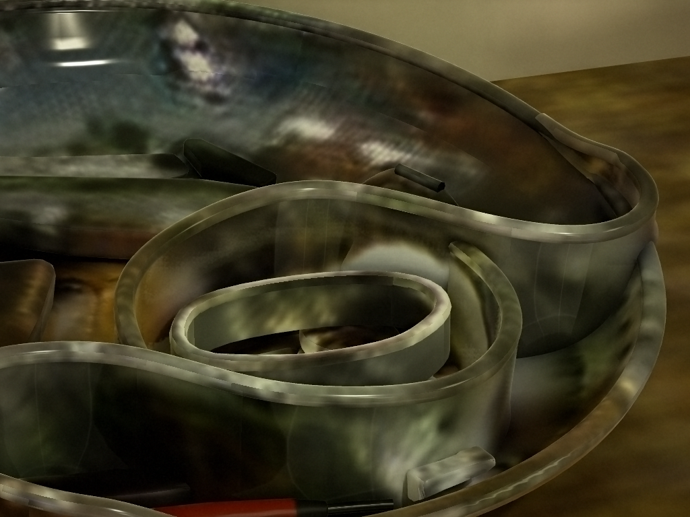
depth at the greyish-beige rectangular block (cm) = 56.6
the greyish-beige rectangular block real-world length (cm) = 2.2
